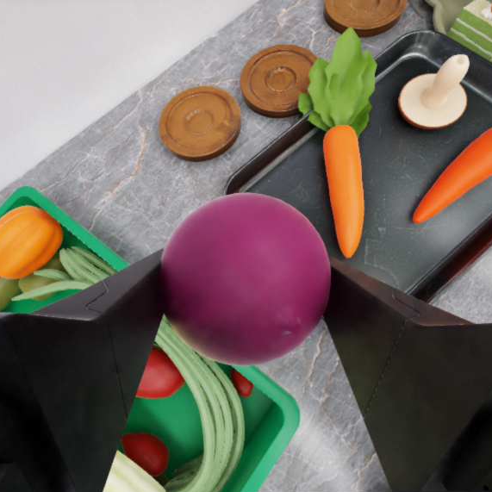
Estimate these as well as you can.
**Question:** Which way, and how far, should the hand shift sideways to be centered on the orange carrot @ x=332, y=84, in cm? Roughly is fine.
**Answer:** Right by 11 cm.

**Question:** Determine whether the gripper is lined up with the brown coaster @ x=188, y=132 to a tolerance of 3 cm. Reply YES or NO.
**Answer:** NO.

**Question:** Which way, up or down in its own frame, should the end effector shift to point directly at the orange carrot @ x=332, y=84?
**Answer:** Up.

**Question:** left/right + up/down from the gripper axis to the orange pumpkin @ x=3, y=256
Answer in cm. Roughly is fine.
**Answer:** Left by 22 cm and down by 7 cm.

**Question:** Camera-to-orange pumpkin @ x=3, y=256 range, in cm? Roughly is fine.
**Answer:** 26 cm.

